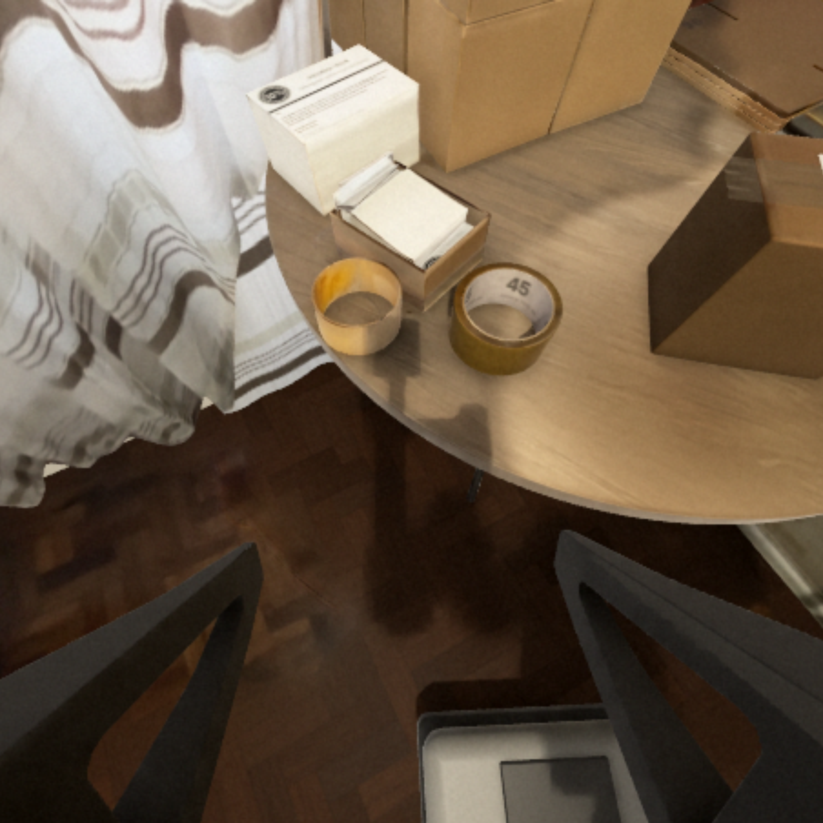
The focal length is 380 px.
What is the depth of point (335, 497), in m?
1.081
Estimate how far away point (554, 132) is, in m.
0.475
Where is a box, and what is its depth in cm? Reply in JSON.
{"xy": [647, 26], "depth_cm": 41.4}
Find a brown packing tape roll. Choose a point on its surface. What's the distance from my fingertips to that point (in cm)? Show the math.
Where the fingertips would meet: pixel (408, 554), depth ≈ 11.3 cm
Brown packing tape roll: pixel (481, 355), depth ≈ 32.9 cm
Ahead = object depth − fingertip depth = 32.9 − 11.3 = 21.6 cm
Right of the fingertips ≈ 7.0 cm
Down from the fingertips ≈ -10.6 cm
Straight-line distance = √(ahead² + right² + down²) = √(21.6² + 7.0² + (-10.6)²) = 25.1 cm
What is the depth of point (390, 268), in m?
0.343
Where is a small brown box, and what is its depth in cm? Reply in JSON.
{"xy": [782, 212], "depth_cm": 24.5}
